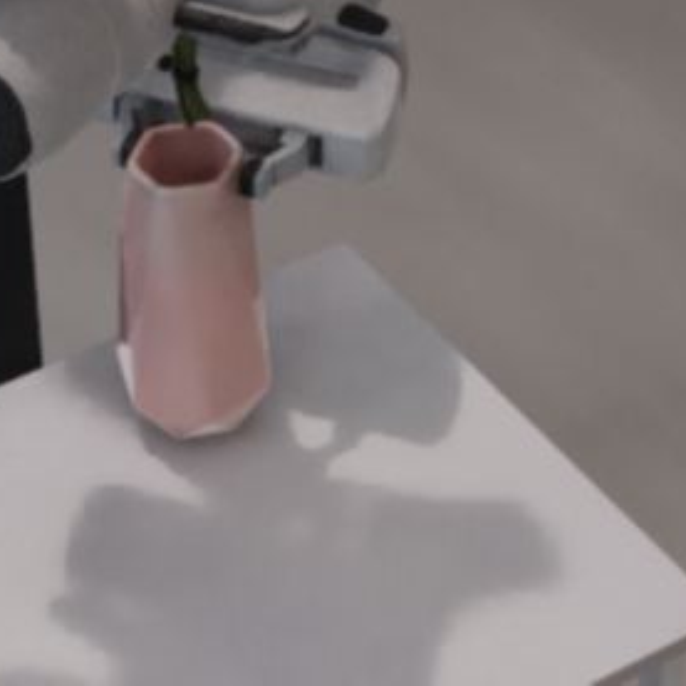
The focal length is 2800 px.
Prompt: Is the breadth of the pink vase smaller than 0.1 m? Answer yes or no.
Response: yes

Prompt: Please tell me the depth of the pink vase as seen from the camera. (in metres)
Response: The photo places the pink vase at a depth of 1.60 m.

